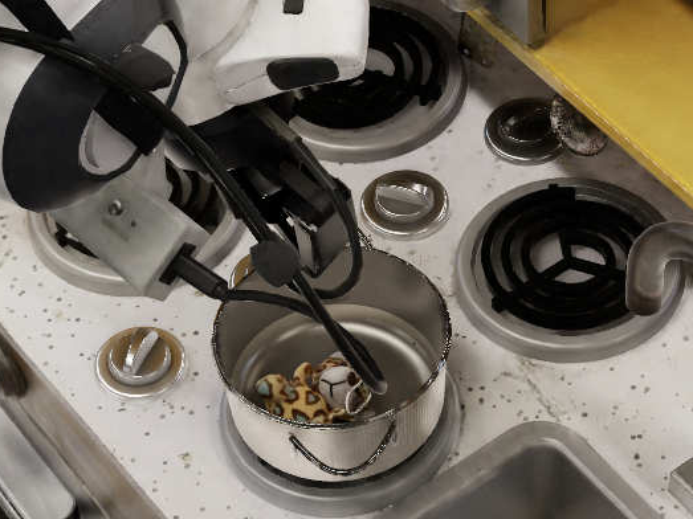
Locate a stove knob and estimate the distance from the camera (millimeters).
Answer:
(532,123), 1588 millimeters

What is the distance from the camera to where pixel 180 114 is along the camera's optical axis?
1175 mm

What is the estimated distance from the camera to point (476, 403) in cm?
147.0

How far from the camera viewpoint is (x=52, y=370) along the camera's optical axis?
1.51 metres

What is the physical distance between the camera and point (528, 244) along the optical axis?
4.992 ft

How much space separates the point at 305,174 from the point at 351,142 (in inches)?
12.16

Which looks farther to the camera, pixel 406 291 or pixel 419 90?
pixel 419 90

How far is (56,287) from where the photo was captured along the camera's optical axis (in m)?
1.55

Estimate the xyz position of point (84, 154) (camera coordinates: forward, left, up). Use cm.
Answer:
(106.4, 10.7, 4.3)

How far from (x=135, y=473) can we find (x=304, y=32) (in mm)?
381

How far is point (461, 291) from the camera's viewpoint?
151.2 cm

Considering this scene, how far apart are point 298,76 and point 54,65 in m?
0.16

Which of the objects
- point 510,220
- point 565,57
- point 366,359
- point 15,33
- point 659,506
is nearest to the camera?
point 15,33

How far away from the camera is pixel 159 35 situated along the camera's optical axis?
42.41 inches

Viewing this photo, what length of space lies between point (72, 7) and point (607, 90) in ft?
1.09

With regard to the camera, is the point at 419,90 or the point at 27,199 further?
the point at 419,90

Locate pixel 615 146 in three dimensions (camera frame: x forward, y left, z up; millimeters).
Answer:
(1589, -164, 69)

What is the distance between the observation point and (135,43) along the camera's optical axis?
1061mm
